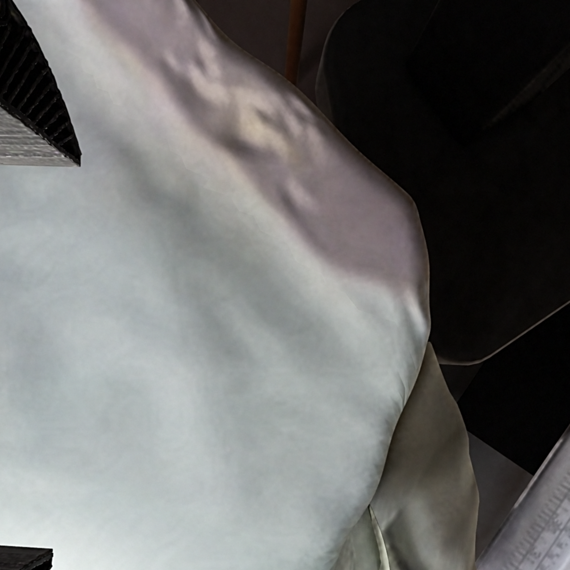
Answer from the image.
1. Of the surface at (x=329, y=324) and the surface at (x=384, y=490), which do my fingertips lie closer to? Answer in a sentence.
It's the surface at (x=329, y=324).
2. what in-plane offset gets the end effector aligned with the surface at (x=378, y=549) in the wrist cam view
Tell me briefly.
Approximately 4.0 inches right and 4.2 inches down.
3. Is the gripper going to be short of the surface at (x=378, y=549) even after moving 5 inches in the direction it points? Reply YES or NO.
YES
